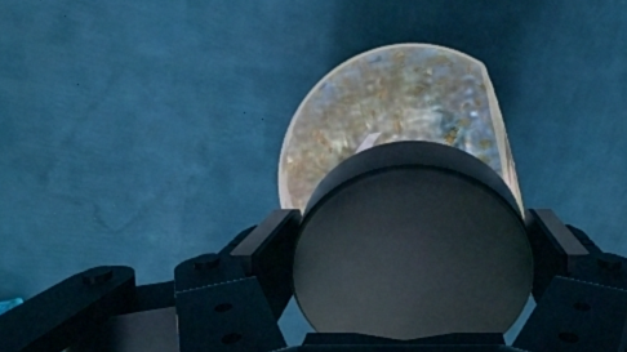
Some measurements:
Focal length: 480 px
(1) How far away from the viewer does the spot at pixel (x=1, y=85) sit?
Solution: around 11.1 inches
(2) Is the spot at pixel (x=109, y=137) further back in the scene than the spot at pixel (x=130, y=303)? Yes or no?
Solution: yes
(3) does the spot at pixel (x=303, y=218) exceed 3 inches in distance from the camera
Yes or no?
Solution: yes
